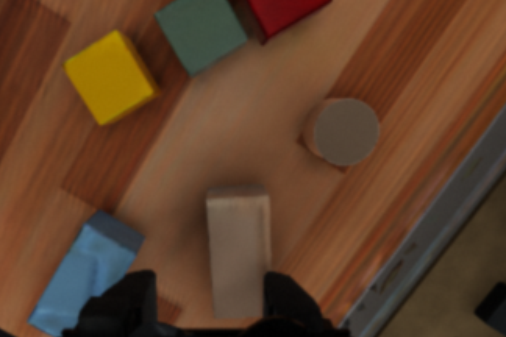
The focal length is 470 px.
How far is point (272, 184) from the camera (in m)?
0.241
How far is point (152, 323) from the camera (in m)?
0.091
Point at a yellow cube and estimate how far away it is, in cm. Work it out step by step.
Position in the image: (121, 83)
Edge pixels: (81, 97), (141, 59)
Size in pixels = √((141 − 81)² + (97 − 59)²) = 71 px
True size ≈ 3.2 cm
Depth = focal length × true size / size in pixels = 470 × 3.2 / 71 = 21.2 cm
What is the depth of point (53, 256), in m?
0.249
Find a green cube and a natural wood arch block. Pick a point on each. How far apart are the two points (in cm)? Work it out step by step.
Green cube: at (205, 22), depth ≈ 19.3 cm
Natural wood arch block: at (242, 251), depth ≈ 21.9 cm
Offset across the image ≈ 9.8 cm
Depth offset = 21.9 − 19.3 = 2.6 cm
Distance = √(offset across the image² + depth offset²) = √(9.8² + 2.6²) = 10.1 cm
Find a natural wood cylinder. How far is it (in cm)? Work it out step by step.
Position in the image: (355, 122)
Edge pixels: (303, 131), (379, 131)
Size in pixels = 379 − 303 = 76 px
True size ≈ 3.5 cm
Depth = focal length × true size / size in pixels = 470 × 3.5 / 76 = 21.6 cm
